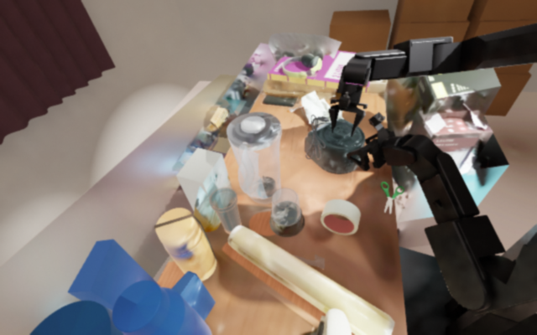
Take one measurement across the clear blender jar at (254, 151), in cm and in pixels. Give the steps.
Actual size ~ 26.7 cm
Edges: (254, 112), (254, 200)
Size in pixels = 200 - 112 = 88 px
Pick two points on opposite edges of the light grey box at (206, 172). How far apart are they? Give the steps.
Actual size ~ 13.3 cm
Edges: (181, 186), (224, 163)
Size in pixels = sqrt((224 - 181)**2 + (186 - 163)**2) = 49 px
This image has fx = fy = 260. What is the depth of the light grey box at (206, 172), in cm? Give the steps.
Distance from the camera = focal length * actual size / size in pixels = 260 * 13.3 / 49 = 70.6 cm
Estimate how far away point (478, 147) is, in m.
1.008
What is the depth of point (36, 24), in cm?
160.7
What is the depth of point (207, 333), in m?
0.514
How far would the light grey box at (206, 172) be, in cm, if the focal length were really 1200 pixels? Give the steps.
Distance from the camera = focal length * actual size / size in pixels = 1200 * 13.3 / 49 = 325.7 cm
